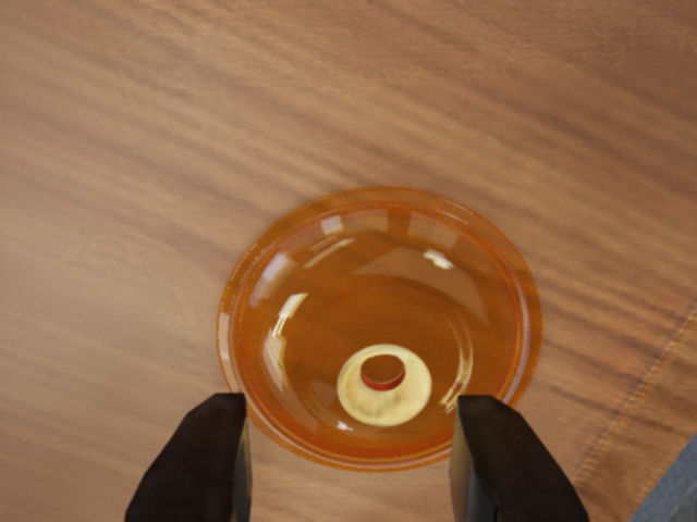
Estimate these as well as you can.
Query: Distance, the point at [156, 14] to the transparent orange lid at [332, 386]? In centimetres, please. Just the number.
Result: 10.2
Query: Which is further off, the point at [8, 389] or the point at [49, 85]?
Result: point at [8, 389]
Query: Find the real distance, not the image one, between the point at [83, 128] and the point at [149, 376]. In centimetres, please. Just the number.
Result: 7.2
